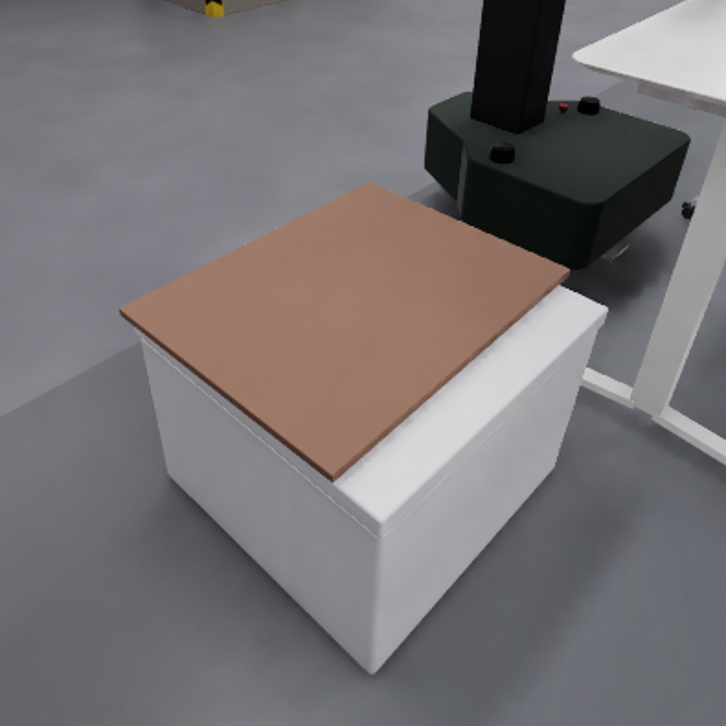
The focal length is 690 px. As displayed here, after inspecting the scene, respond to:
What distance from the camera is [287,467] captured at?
1.008 meters

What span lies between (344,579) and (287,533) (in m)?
0.128

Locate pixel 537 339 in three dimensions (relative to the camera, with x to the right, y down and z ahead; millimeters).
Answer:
(283, -41, 1130)

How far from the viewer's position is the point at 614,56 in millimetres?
1143

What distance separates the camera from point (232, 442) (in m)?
1.112

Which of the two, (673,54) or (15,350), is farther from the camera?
(15,350)

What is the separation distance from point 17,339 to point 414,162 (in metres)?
1.478

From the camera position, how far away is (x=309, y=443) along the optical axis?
940 mm

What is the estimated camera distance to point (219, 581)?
1.291 meters

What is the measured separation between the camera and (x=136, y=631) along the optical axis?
122.3 centimetres

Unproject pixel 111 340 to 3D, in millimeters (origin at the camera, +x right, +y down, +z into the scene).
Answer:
(-636, -60, 1753)

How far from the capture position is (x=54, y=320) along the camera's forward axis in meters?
1.804

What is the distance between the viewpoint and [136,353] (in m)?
1.721

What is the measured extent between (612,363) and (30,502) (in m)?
1.351

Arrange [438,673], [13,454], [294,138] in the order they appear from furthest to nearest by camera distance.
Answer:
[294,138]
[13,454]
[438,673]

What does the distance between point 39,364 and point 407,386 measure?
1.075m

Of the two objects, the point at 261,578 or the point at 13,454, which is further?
the point at 13,454
